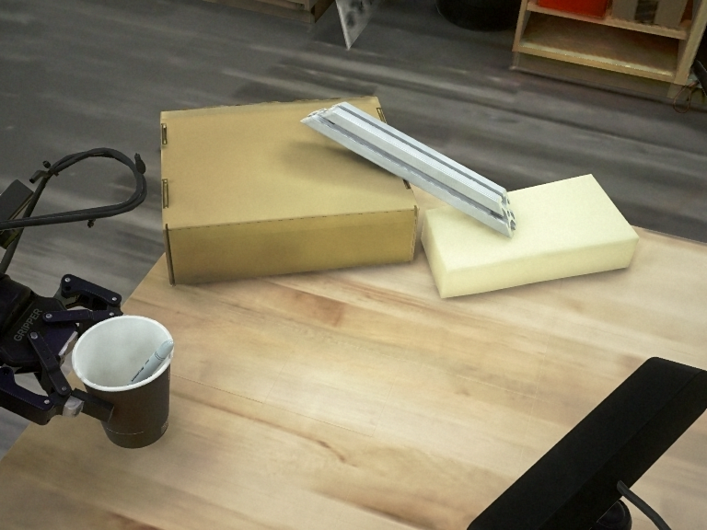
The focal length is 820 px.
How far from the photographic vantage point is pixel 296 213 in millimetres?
960

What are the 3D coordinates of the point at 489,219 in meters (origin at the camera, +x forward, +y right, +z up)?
(0.997, 0.165, 0.056)

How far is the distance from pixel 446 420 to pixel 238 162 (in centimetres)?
41.6

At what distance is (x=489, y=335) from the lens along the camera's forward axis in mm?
953

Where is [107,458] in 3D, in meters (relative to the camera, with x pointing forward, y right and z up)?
(0.808, -0.243, -0.191)

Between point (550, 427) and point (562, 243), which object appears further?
point (562, 243)

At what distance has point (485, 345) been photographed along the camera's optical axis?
3.088 ft

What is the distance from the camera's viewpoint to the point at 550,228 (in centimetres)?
102.1

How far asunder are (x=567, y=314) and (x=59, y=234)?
1764 mm

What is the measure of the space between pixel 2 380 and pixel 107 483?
16.0cm

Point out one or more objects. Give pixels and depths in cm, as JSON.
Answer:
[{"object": "silver metal rail", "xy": [411, 159], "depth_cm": 100.1}, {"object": "pale yellow foam block", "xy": [475, 252], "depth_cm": 98.1}, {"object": "marker pen", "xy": [144, 374], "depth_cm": 73.7}]

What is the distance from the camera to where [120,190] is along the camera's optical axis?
251.4cm

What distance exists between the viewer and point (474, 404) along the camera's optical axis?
2.882 feet

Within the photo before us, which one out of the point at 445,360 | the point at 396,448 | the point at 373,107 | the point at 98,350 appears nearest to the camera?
the point at 98,350

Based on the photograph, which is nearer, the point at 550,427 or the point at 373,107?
the point at 550,427

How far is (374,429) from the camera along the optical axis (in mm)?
849

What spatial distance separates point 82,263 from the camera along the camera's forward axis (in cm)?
226.8

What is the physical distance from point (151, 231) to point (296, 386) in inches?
63.09
